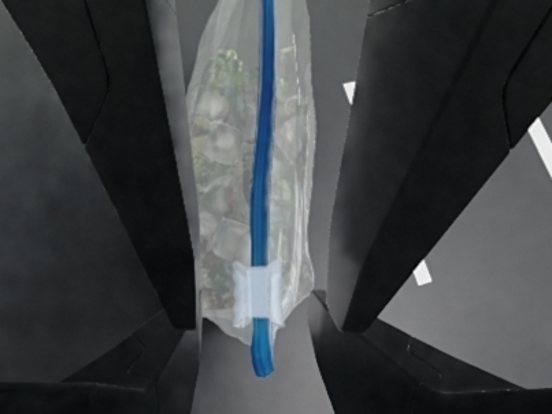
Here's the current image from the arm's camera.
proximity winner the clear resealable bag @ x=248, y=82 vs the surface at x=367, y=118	The surface at x=367, y=118.
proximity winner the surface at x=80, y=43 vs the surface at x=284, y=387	The surface at x=80, y=43.
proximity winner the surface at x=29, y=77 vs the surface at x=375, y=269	The surface at x=375, y=269.
